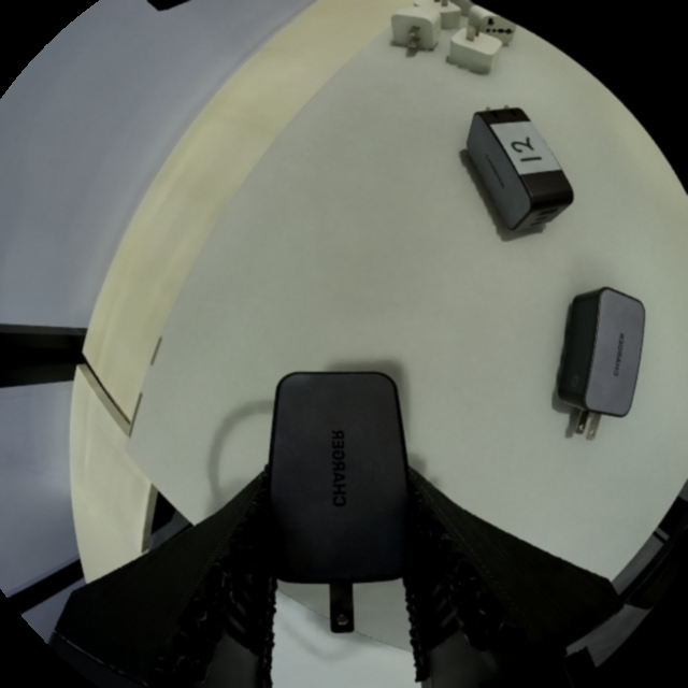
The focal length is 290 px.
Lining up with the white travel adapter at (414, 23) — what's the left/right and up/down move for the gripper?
The sideways and vertical offset from the gripper's axis to the white travel adapter at (414, 23) is 61 millimetres to the right and 271 millimetres up.
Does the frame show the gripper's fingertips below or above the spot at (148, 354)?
The gripper's fingertips appear below the spot at (148, 354) in the frame.
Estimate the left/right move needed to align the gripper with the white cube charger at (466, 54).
The side offset from the fingertips to the white cube charger at (466, 54) works out to 99 millimetres to the right.
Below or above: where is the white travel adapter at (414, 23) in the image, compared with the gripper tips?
In the image, the white travel adapter at (414, 23) is above the gripper tips.
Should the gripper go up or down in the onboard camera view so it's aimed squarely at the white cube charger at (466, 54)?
To be aimed dead at the white cube charger at (466, 54), I should move in my camera view up.
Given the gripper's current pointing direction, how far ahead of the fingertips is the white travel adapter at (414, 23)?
Only counting the approach direction, the white travel adapter at (414, 23) is forward of the fingertip plane by 127 millimetres.
